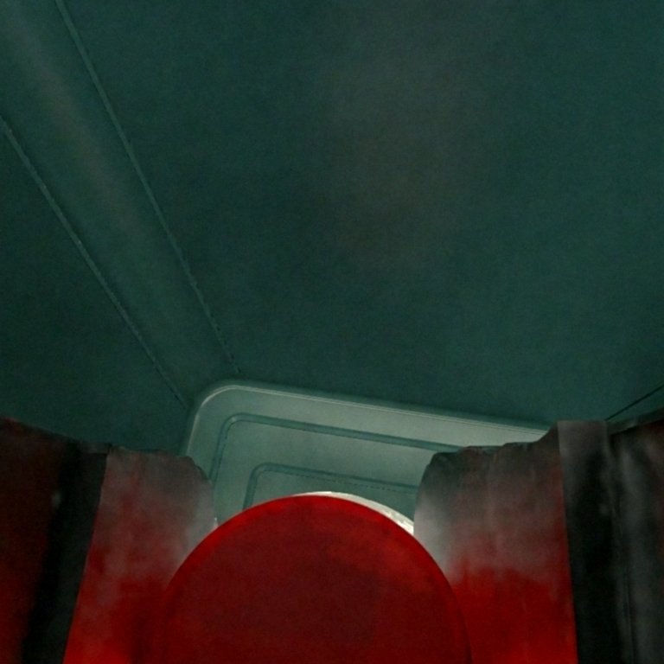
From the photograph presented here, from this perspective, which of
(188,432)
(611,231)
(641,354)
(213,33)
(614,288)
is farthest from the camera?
(188,432)

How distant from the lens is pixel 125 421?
0.746 ft

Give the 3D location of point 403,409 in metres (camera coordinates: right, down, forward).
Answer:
(0.035, 0.038, 0.306)

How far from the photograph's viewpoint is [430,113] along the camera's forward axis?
13.7 cm

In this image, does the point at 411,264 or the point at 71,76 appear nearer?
the point at 71,76

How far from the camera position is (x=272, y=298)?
0.735ft

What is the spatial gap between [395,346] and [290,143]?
0.112 meters

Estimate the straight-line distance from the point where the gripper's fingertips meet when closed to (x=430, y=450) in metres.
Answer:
0.222

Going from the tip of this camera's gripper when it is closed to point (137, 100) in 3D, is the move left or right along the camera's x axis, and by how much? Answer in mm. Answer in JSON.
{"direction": "left", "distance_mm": 44}

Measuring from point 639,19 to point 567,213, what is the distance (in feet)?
0.179

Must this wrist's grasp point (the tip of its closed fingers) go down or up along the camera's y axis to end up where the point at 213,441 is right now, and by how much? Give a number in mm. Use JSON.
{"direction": "down", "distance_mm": 38}

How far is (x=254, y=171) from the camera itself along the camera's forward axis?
0.533 ft

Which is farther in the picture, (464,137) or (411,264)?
(411,264)

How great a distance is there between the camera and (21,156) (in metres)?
0.144

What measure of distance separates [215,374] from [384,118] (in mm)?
188

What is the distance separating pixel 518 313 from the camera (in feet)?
0.678

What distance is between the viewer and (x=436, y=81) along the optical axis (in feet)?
0.423

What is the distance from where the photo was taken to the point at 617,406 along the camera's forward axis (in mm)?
266

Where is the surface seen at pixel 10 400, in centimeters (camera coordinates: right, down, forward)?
(-8.1, 1.7, 15.6)

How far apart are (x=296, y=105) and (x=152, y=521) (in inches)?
4.15

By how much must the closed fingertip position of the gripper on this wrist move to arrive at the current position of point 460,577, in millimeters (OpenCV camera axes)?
(16, 11, -21)

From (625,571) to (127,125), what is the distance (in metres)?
0.150

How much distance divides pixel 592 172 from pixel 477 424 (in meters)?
0.179

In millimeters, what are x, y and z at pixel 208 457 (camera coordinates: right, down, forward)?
(-59, 60, 296)

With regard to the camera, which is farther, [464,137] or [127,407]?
[127,407]

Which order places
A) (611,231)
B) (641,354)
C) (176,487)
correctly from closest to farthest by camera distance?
(176,487), (611,231), (641,354)

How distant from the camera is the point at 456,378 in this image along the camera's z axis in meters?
0.264
